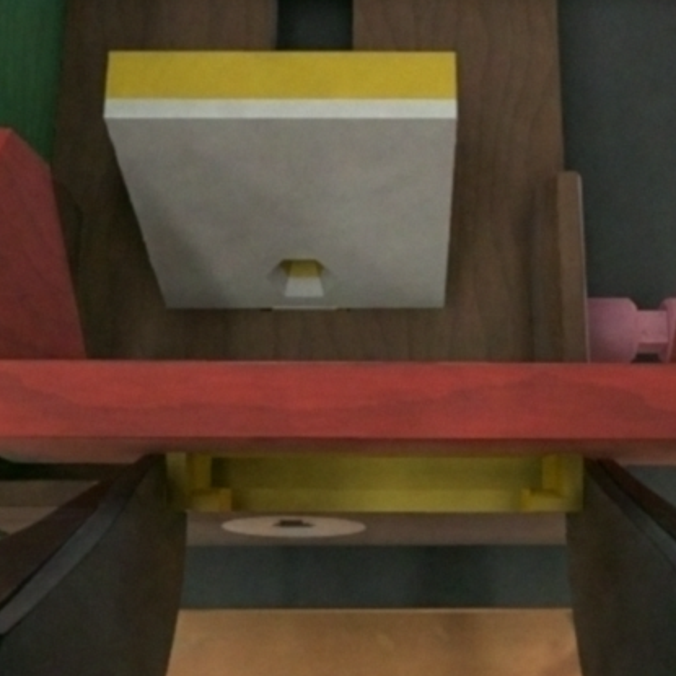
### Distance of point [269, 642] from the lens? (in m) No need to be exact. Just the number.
0.21

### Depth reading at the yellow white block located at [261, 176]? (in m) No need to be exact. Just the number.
0.17

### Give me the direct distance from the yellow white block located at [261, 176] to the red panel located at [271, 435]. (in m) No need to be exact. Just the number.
0.07

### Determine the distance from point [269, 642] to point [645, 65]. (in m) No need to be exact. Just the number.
0.14

